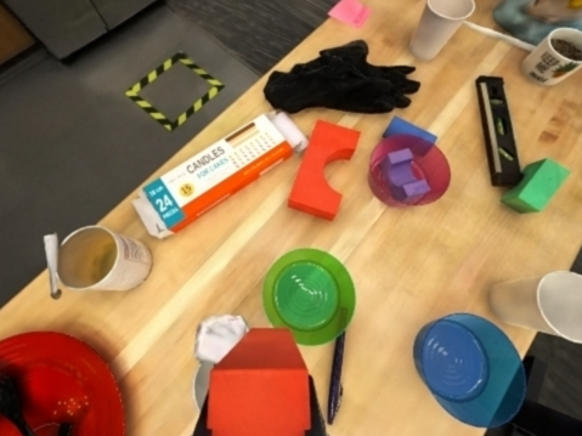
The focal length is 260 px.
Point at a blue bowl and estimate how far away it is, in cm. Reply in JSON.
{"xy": [490, 372], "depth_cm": 33.8}
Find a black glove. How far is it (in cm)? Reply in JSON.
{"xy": [369, 92], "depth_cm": 42.6}
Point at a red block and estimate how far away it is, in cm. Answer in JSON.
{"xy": [270, 413], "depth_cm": 8.8}
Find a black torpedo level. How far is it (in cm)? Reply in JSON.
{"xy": [486, 94], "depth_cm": 46.6}
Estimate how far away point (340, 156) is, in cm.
43.1
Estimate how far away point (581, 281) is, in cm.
30.0
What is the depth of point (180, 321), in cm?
36.5
